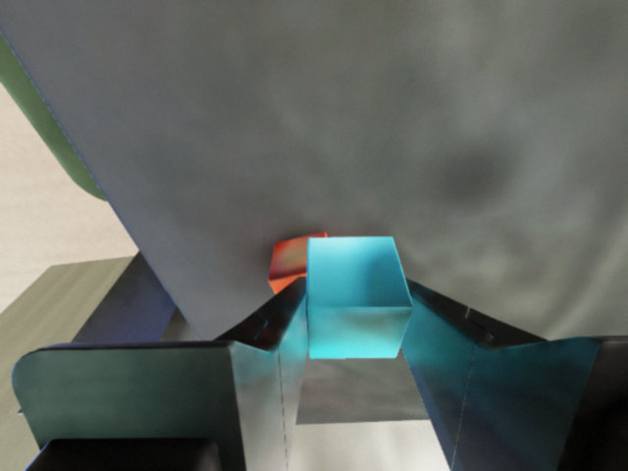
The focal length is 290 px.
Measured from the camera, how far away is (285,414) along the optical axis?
0.066m

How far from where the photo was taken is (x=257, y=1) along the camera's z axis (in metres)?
0.100

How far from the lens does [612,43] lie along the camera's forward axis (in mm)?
106

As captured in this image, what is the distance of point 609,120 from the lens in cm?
12.3

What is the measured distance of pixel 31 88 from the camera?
594 mm

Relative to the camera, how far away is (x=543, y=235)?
0.524ft

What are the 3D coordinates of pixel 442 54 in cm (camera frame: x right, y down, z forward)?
(4.8, -6.8, 10.9)

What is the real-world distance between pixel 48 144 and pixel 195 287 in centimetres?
75.8

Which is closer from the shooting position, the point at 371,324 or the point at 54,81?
the point at 371,324

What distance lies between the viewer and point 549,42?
0.348ft

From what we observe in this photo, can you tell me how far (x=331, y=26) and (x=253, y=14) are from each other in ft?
0.090

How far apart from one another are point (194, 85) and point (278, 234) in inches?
3.12

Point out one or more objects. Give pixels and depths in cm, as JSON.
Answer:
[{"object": "cyan block", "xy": [346, 277], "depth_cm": 8.8}]

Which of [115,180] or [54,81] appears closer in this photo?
[54,81]

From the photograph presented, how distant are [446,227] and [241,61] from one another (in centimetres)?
12.6

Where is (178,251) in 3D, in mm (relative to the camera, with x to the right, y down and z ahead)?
(-79, 9, 170)

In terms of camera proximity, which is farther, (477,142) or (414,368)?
(477,142)

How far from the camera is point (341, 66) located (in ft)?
0.365
